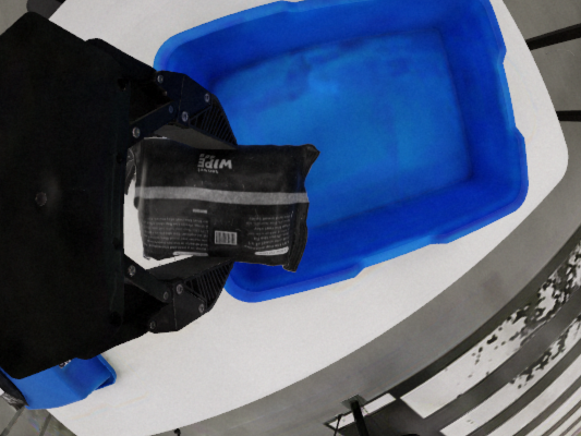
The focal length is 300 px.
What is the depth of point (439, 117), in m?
0.316
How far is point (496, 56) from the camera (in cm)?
24.1
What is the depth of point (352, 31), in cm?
27.4
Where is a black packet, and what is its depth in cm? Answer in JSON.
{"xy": [247, 212], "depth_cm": 17.4}
